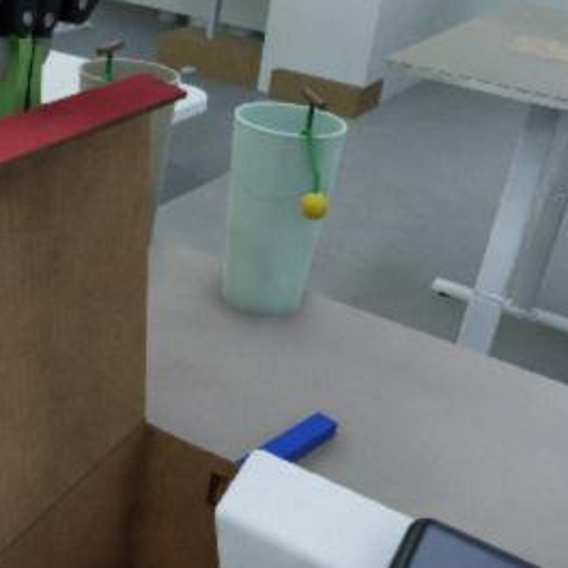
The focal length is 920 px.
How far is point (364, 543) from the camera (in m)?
0.128
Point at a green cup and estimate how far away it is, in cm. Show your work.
Location: (274, 183)
Edge pixels: (267, 315), (282, 103)
Size in pixels = √((282 − 267)² + (315 − 103)²) = 213 px
Real size ≈ 17.3 cm
Depth = focal length × real size / size in pixels = 920 × 17.3 / 213 = 74.7 cm
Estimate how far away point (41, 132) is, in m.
0.279
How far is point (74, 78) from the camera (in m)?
1.386
